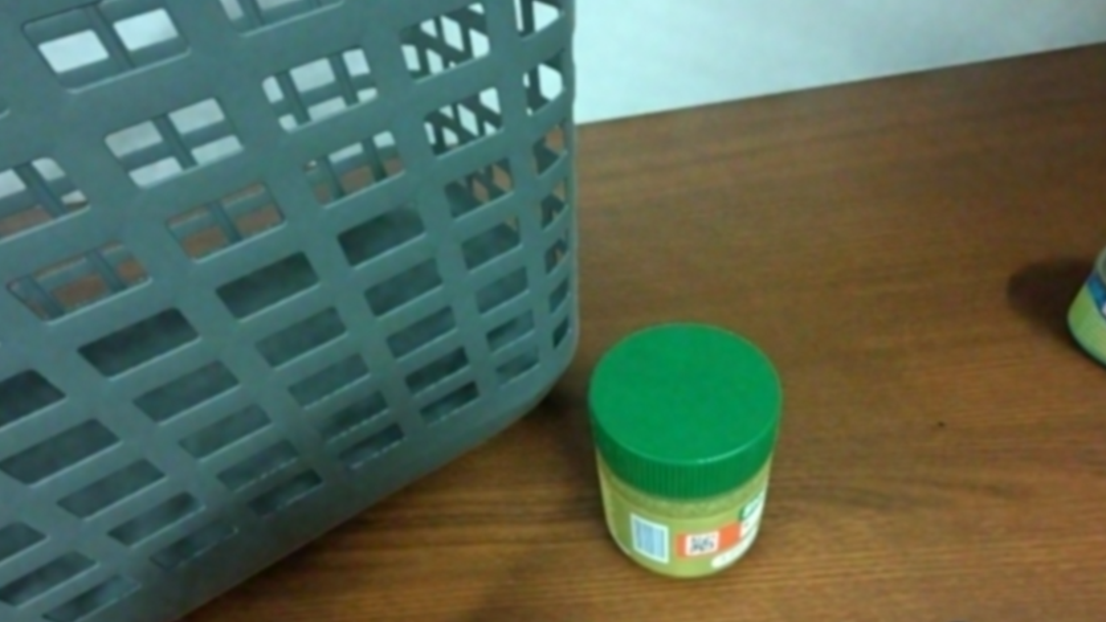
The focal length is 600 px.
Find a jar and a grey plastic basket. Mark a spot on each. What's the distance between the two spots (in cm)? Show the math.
Jar: at (703, 548), depth: about 22.2 cm
Grey plastic basket: at (376, 377), depth: about 22.0 cm
Gap across the image: about 13.6 cm
Depth gap = 22.2 - 22.0 = 0.2 cm
Straight-line distance = sqrt(gap across the image^2 + depth gap^2) = sqrt(13.6^2 + 0.2^2) = 13.6 cm
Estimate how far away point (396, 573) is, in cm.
26.5
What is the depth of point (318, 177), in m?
0.396
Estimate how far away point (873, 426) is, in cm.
28.3
